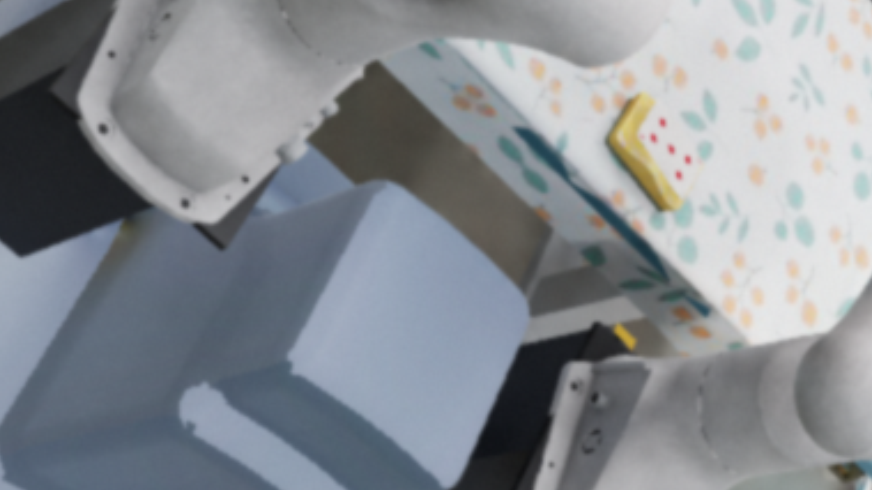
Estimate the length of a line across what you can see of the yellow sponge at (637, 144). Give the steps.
True size ≈ 10.2 cm
Edges: (625, 105), (657, 209)
Apparent size = √((657 − 625)² + (209 − 105)²) = 109 px
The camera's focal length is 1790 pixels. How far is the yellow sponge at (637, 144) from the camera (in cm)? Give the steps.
Distance from the camera = focal length × true size ÷ apparent size = 1790 × 10.2 ÷ 109 = 167.5 cm
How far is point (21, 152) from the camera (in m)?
1.487
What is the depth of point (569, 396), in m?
1.576
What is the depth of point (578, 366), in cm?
158.9
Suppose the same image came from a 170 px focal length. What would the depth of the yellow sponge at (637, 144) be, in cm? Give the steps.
Distance from the camera = focal length × true size ÷ apparent size = 170 × 10.2 ÷ 109 = 15.9 cm
